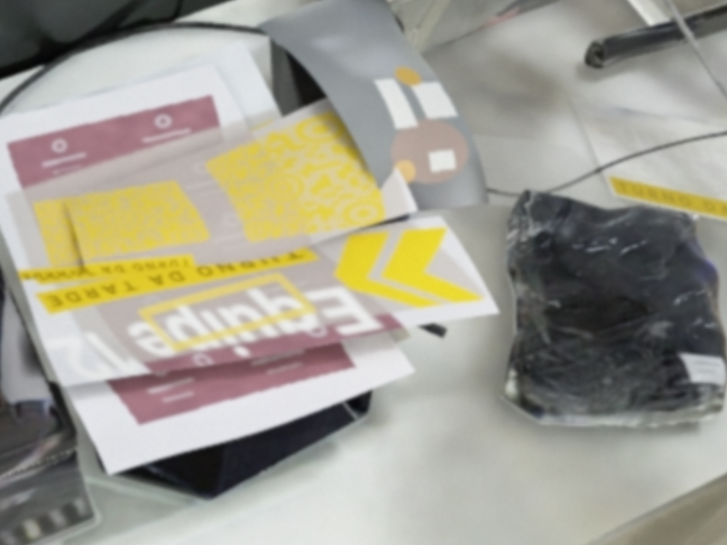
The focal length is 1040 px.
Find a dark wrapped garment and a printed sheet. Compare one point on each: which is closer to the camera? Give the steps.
Dark wrapped garment: pixel (625, 320), depth ≈ 82.8 cm
Printed sheet: pixel (172, 204), depth ≈ 74.7 cm
Comparison: 74.7 < 82.8
Closer: printed sheet
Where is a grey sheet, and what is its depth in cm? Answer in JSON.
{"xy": [345, 31], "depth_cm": 81.8}
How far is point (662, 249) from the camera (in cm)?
87.0
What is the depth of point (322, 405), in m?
0.674
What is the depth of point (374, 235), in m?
0.728
